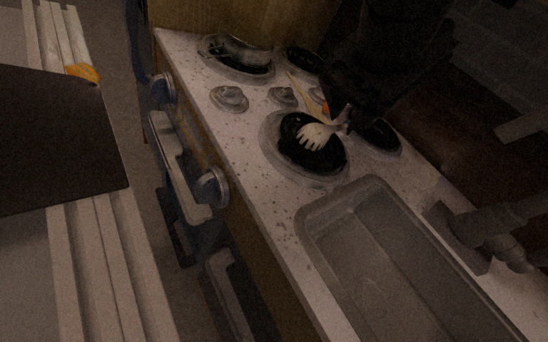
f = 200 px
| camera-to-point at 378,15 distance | 14.2 cm |
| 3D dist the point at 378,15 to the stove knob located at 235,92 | 17.7 cm |
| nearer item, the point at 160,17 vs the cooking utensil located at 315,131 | The cooking utensil located at 315,131 |
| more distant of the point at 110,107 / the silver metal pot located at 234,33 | The point at 110,107 |
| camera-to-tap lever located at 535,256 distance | 22.7 cm |
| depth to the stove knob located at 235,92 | 27.0 cm |
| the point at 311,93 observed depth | 37.6 cm |
